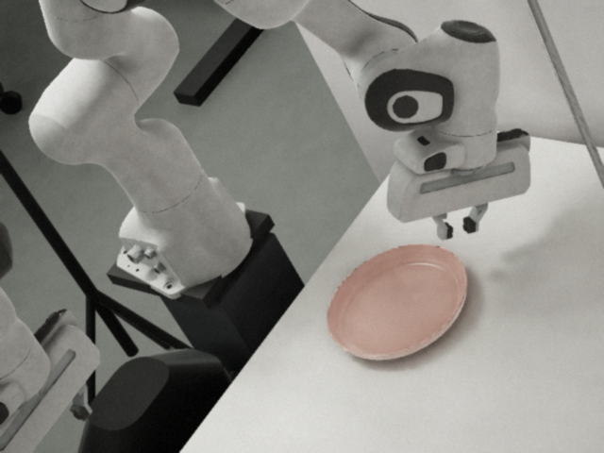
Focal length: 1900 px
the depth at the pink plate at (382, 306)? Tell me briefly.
2.6 m.
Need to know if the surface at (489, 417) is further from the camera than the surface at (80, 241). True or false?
False.
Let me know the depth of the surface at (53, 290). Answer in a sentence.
That's 4.2 m.
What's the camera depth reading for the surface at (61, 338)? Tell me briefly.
Around 2.1 m.
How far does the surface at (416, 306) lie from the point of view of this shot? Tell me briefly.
Approximately 2.5 m.
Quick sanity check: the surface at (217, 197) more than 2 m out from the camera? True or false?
True.
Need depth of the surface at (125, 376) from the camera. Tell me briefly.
2.7 m, roughly.
